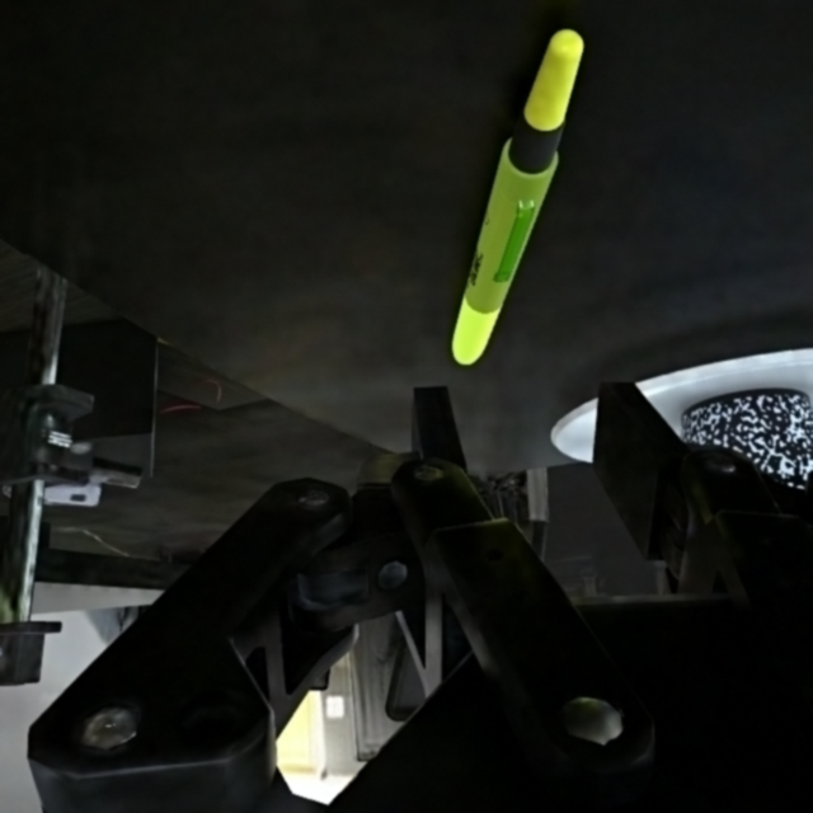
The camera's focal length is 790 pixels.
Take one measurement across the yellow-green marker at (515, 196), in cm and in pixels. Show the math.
True size: about 1.2 cm
Edges: (492, 189), (541, 205)
Size in the image = sqrt((541 - 492)^2 + (205 - 189)^2) = 52 px
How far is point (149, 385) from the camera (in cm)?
187.5
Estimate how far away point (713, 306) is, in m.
0.279
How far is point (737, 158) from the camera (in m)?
0.192
